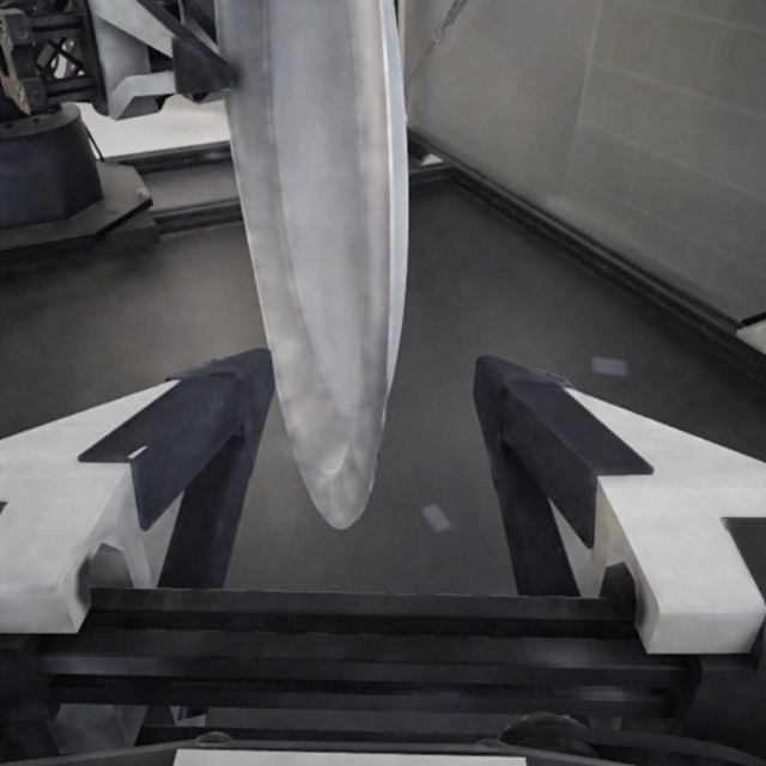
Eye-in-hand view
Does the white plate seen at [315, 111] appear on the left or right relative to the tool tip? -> Left, I think.
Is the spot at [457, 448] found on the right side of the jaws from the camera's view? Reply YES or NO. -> YES
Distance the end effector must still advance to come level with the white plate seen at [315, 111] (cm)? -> The white plate seen at [315, 111] is 12.7cm ahead.
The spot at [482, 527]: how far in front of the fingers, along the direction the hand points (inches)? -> About 5.6in.
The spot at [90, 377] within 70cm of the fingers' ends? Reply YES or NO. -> YES
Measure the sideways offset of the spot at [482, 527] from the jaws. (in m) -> 0.052m to the right, approximately.
